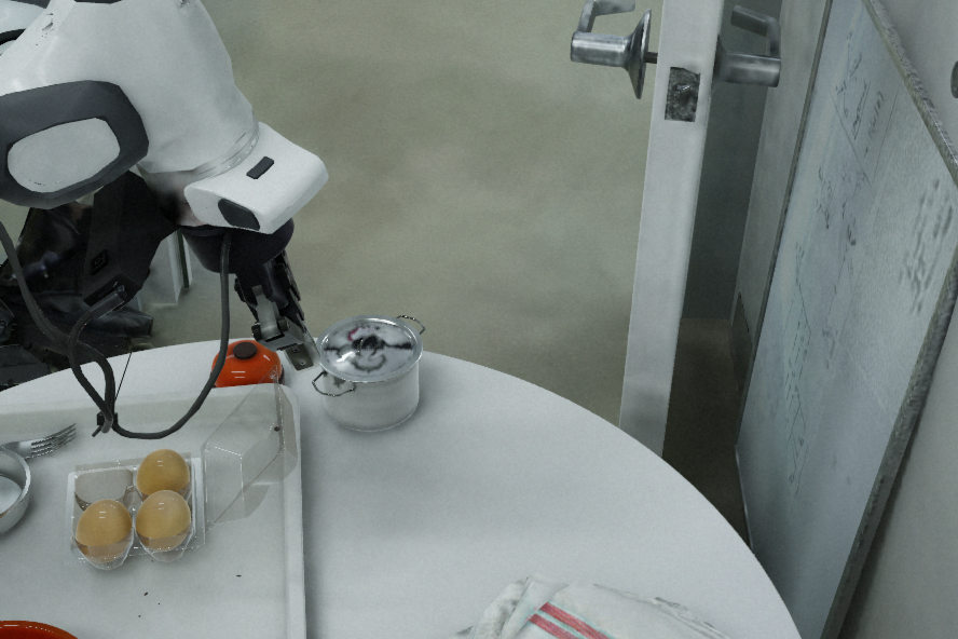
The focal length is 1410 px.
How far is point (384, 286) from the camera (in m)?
2.66
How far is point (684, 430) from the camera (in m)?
2.39
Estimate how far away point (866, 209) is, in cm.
167.8
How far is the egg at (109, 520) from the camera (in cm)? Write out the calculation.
Actual size ≈ 4.2 cm
Edge pixels: (76, 526), (130, 517)
Size in pixels = √((130 - 76)² + (526 - 517)²) = 55 px
Distance = focal length · actual size / size in pixels = 1410 · 4.2 / 55 = 107.7 cm
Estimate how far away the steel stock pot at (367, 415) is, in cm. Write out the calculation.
Actual size ≈ 8.8 cm
Edge pixels: (323, 400), (418, 395)
Size in pixels = √((418 - 323)² + (400 - 395)²) = 95 px
Distance = focal length · actual size / size in pixels = 1410 · 8.8 / 95 = 130.6 cm
